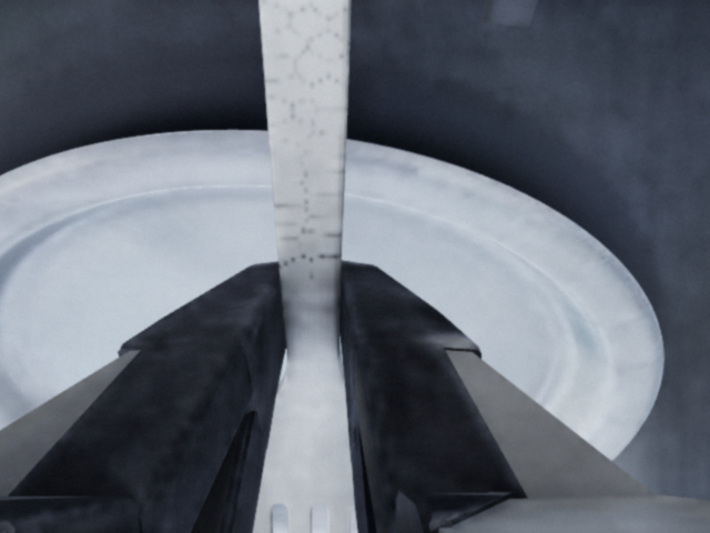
| the spot at pixel x=602, y=303 distance from viewpoint | 8.2 inches |
| the spot at pixel x=367, y=341 depth | 3.1 inches |
| farther target (the spot at pixel x=425, y=198, the spot at pixel x=338, y=217) | the spot at pixel x=425, y=198 |
| nearest pick (the spot at pixel x=513, y=97, the spot at pixel x=91, y=354) | the spot at pixel x=513, y=97 |
